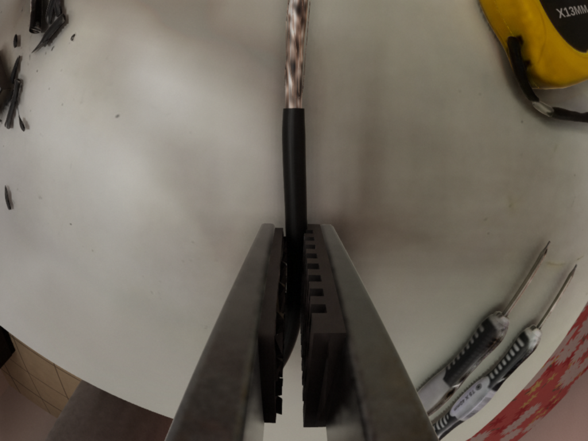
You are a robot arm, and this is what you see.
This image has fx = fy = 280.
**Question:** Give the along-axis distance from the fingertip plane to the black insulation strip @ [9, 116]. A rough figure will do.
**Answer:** 2 centimetres

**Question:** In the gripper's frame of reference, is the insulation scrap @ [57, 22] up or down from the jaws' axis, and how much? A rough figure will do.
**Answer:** up 8 centimetres

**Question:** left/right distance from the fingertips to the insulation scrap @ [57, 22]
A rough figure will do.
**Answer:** left 9 centimetres

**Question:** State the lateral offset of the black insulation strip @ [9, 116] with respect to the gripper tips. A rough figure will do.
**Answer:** left 12 centimetres

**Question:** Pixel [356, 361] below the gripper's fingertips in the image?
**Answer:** yes

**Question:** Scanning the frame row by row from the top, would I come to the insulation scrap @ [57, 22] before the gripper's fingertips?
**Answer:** yes

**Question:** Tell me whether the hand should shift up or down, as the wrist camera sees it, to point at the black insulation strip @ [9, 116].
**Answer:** up

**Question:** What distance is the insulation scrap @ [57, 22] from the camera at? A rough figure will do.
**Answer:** 6 centimetres

